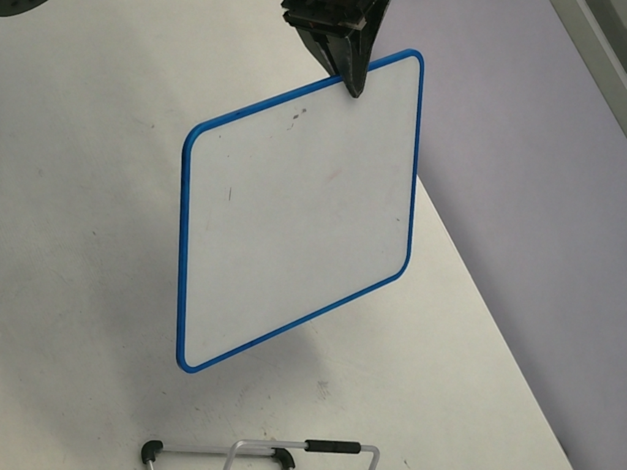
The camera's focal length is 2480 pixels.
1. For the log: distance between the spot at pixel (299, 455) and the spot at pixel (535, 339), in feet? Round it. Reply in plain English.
About 1 ft, straight-line.
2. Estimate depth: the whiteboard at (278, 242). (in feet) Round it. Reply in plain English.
Its depth is about 7 ft.
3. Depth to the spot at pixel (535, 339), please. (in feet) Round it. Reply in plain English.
8 ft from the camera.
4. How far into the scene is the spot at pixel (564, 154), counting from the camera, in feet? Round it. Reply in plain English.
Somewhere near 8 ft.
